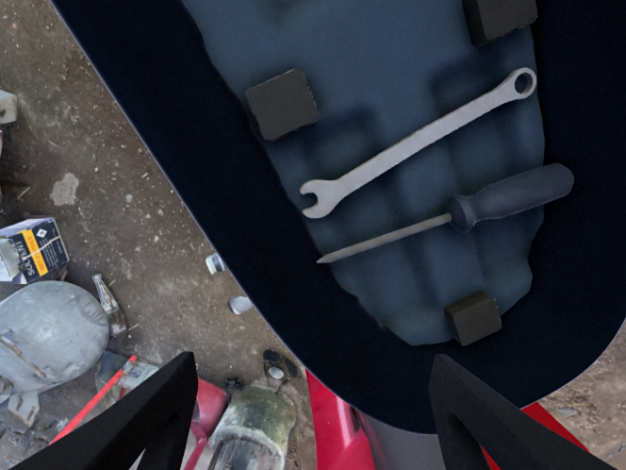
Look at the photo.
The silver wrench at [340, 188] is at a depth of 19.8 cm.
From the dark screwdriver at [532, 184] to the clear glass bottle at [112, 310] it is 135.6 cm.
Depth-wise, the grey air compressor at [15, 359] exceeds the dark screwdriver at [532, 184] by 74.0 cm.
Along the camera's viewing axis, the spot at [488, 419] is 7.4 cm out.
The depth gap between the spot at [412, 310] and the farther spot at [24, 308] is 75.3 cm.
